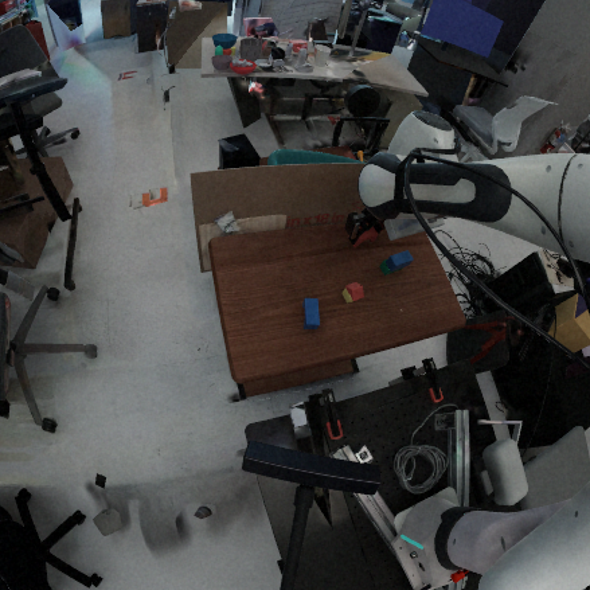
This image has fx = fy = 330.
measured depth of pixel <428, 512>	50.1 cm.
further back: pixel <444, 561> or the brown panel at <211, 229>	The brown panel at <211, 229>.
true distance the brown panel at <211, 229> to the cardboard sheet at <304, 196>	23.4 cm.
farther target (pixel <542, 351>, the cardboard sheet at <304, 196>)	Pixel <542, 351>.
greater camera distance (pixel <526, 394>, pixel <379, 308>)	Pixel <526, 394>.
camera-to-pixel <489, 449> distance	63.5 cm.
pixel <346, 530> depth estimate	55.5 cm.
3D distance between pixel <542, 351> and pixel <489, 449>	89.5 cm.
